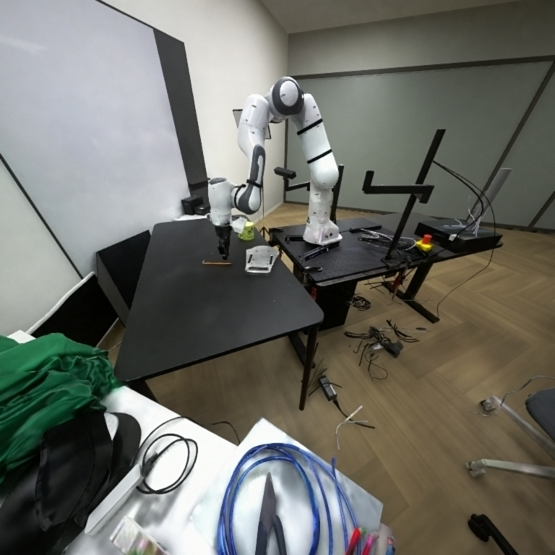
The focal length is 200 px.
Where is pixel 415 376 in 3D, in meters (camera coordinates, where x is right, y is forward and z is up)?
(0.935, 1.368, -0.670)

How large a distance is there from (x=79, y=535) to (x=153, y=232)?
1.38 meters

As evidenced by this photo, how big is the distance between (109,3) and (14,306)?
6.084 ft

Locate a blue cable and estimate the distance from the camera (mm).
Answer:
(302, 452), 446 mm

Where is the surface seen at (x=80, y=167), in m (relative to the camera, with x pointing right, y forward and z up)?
(-1.213, 1.241, 0.679)

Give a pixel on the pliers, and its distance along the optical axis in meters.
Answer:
(269,497), 0.382 meters

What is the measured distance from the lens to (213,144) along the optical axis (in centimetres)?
226.5

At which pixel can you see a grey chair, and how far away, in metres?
[497,465], 0.881 metres

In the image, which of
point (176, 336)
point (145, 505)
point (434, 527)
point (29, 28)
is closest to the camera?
point (145, 505)

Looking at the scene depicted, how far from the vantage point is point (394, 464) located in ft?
3.27

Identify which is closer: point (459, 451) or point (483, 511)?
point (483, 511)

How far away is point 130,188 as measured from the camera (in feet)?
5.05

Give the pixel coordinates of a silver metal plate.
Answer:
(259, 256)

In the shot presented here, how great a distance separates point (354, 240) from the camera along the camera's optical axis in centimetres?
126.4

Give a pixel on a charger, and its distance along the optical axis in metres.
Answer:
(126,490), 0.382 metres

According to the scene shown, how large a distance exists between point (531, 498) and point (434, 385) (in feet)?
1.70

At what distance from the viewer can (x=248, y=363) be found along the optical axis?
141.9 cm

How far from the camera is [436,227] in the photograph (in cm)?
127.3

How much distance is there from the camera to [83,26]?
1127 mm

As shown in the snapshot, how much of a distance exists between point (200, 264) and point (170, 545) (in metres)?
0.91

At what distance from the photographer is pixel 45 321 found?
3.239 ft

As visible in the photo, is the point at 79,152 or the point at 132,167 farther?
the point at 132,167
